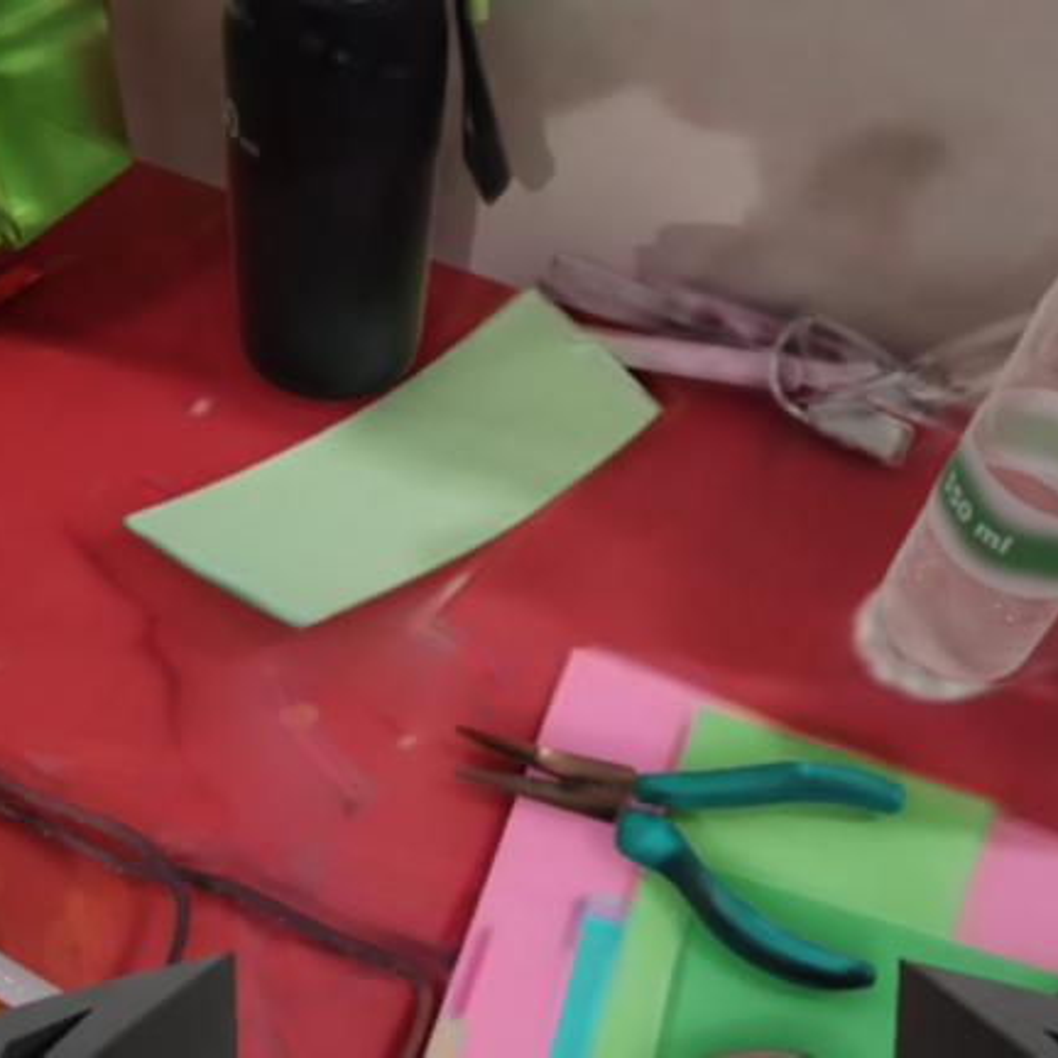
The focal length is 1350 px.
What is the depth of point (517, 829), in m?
0.45
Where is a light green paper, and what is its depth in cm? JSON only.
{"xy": [346, 510], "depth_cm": 52.8}
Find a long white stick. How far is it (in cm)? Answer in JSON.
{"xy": [20, 980], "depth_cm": 28.2}
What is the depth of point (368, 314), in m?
0.53
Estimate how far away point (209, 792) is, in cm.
45.0
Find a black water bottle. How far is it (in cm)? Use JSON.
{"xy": [344, 238], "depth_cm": 50.1}
